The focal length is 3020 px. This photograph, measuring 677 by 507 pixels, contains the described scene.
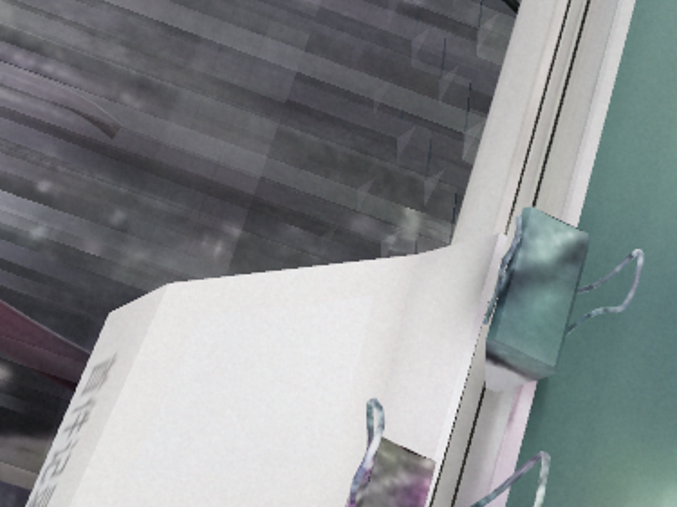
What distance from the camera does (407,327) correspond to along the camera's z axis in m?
0.712

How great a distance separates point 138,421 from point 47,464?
0.024m

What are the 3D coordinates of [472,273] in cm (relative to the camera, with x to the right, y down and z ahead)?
(3.1, 0.5, 70.7)

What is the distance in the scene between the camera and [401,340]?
0.711 meters

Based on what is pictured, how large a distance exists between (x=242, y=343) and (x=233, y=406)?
0.057 ft

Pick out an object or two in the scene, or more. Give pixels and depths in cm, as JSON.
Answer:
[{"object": "small binder clip", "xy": [542, 257], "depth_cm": 69.4}]

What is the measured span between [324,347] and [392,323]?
19mm

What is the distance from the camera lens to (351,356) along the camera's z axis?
70.8cm

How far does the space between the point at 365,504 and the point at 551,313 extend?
0.236ft

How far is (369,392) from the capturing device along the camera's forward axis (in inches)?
27.73

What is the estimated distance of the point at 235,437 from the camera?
0.689 meters

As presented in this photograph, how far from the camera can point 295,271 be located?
71.7 cm

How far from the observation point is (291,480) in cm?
68.7

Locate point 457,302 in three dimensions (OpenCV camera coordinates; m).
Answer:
(0.028, 0.011, 0.703)

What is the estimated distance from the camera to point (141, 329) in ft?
2.300
